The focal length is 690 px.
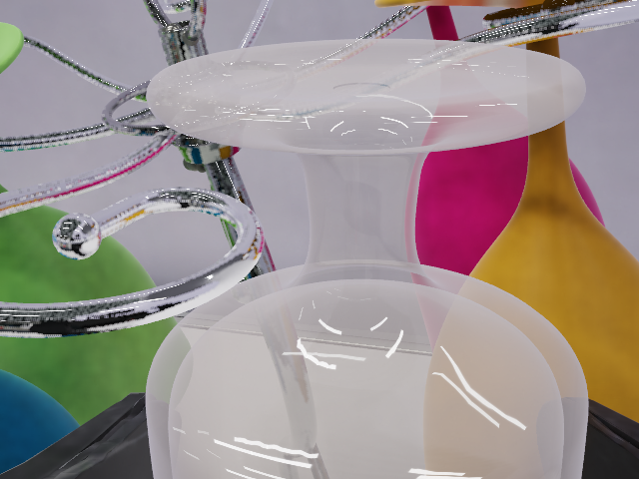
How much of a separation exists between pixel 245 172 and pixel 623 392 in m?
0.445

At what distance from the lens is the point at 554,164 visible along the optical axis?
0.551ft

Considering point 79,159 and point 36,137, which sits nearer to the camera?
point 36,137

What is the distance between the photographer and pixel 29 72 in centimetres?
59.4

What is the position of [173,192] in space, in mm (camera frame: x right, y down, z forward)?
(-26, -8, 120)

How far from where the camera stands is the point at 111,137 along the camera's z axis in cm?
60.3

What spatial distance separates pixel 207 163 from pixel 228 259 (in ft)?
0.363

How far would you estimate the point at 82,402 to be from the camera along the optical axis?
0.918 ft

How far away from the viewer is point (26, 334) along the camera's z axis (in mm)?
84

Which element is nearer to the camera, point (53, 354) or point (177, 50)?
point (177, 50)

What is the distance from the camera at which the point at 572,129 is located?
457 millimetres

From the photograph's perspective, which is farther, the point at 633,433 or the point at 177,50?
the point at 177,50

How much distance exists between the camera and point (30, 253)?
259 mm

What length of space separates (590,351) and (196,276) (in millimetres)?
106

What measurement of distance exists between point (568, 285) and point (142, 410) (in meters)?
0.103

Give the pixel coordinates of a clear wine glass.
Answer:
(276,370)

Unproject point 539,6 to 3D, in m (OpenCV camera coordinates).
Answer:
(0.046, -0.049, 0.144)

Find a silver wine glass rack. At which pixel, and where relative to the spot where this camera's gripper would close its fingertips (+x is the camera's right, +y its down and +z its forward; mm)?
(75, 316), offset (-37, -18, -42)

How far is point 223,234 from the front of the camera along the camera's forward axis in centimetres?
62.0
